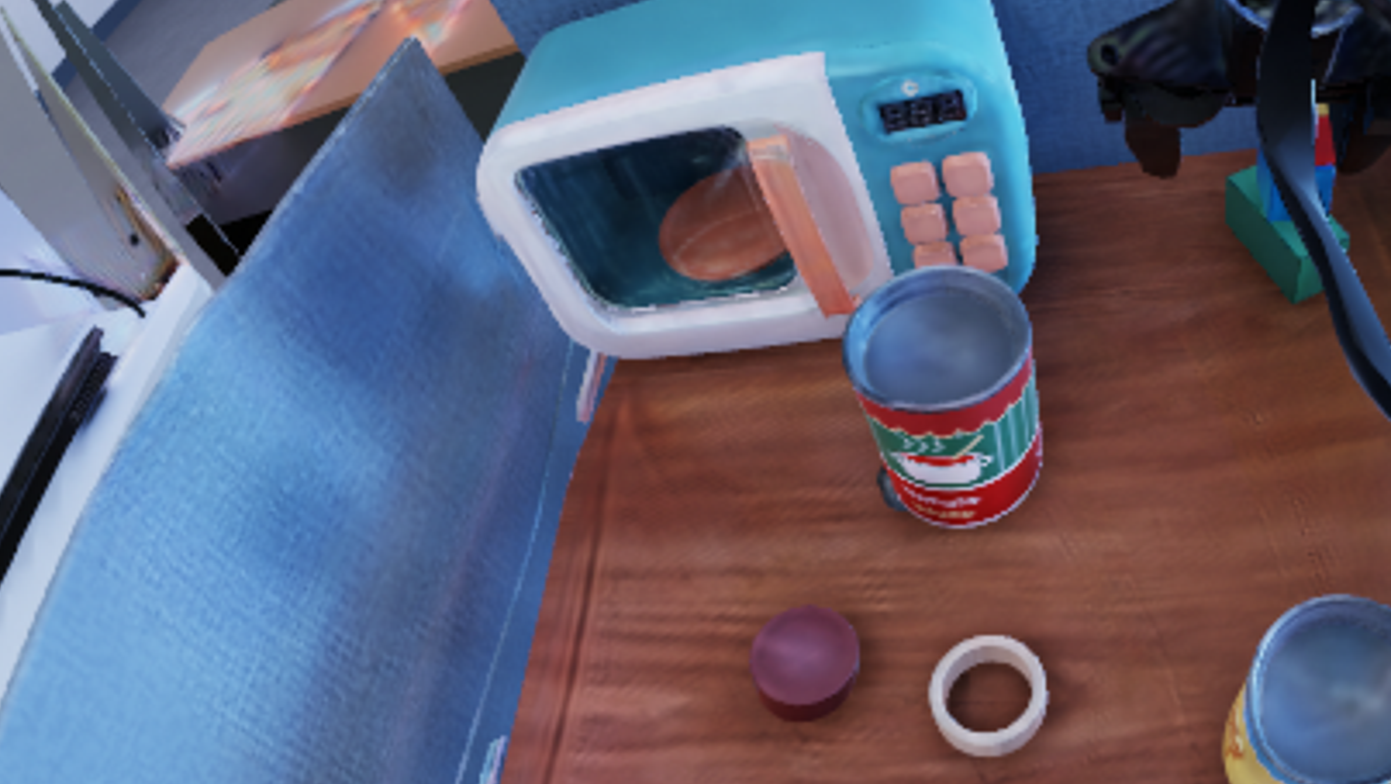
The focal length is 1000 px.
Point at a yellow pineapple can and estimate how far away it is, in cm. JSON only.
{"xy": [1320, 699], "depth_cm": 24.5}
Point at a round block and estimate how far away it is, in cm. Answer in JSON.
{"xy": [819, 647], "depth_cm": 35.4}
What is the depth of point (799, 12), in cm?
37.8
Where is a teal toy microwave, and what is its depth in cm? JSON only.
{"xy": [837, 67], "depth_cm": 34.8}
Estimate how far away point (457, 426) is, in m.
0.611
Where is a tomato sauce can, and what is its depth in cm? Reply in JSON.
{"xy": [957, 419], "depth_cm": 32.9}
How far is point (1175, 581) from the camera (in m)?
0.333
